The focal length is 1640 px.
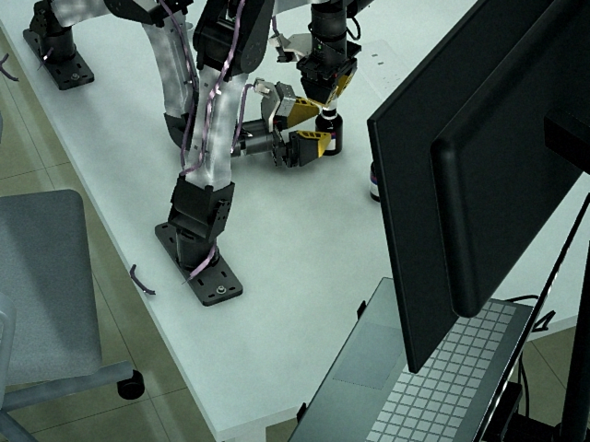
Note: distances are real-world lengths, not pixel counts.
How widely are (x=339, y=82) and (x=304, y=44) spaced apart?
0.290 feet

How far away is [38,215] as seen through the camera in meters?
3.073

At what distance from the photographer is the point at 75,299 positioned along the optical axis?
114.31 inches

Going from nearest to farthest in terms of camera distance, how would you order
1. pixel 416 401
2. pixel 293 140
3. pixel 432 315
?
1. pixel 432 315
2. pixel 416 401
3. pixel 293 140

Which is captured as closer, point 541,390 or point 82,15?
point 82,15

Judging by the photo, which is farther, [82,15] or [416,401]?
[82,15]

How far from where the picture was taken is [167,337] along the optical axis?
247.0 centimetres

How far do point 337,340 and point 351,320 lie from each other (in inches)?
1.83

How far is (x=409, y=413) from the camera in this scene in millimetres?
2171

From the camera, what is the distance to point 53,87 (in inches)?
115.73

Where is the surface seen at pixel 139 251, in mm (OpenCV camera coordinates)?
(-248, 49, 2613)

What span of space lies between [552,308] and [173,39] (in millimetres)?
752

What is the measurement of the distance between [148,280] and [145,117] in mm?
417

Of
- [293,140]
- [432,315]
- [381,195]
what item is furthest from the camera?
[293,140]

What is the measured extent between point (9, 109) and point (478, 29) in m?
2.494

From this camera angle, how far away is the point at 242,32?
2368mm

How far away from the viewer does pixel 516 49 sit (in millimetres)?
1836

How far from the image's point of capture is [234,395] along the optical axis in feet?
7.810

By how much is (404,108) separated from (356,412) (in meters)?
0.644

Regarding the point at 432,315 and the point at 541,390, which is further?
the point at 541,390

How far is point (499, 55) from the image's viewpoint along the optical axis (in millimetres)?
1825

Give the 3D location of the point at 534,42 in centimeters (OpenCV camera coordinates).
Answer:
(26.9, -20.1, 184.2)

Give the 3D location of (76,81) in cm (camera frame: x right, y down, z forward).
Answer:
(-39.2, -25.0, 293.7)
